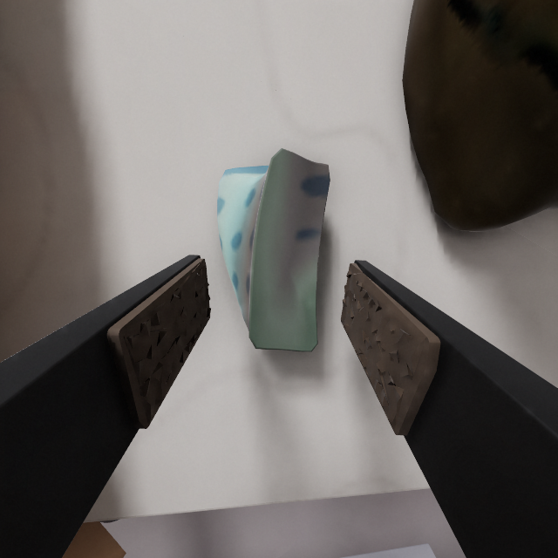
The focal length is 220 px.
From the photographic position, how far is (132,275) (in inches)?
4.78

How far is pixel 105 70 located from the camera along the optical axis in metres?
0.111

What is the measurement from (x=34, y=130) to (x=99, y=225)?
0.189 ft

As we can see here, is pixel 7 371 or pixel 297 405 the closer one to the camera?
pixel 7 371

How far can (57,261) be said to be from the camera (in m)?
0.120

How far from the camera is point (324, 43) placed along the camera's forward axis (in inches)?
4.36

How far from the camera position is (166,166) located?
0.116 m

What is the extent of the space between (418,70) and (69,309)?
0.218 metres

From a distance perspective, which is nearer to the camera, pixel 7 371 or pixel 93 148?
pixel 7 371

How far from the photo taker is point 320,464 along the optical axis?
0.134 meters

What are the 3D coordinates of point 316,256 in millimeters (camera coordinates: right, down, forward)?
(15, -9, 90)

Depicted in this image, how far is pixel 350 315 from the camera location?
7.3cm

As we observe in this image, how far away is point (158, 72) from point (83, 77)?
3.9cm

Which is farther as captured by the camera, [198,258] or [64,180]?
[64,180]

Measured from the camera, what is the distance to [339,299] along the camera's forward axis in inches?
4.87

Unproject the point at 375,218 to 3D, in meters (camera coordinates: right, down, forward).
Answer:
(0.053, -0.034, 0.119)

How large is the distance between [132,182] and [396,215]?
0.145 m

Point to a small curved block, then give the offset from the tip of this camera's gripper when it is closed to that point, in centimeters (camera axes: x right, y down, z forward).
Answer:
[268, 267], offset (-0.4, -1.0, 0.7)
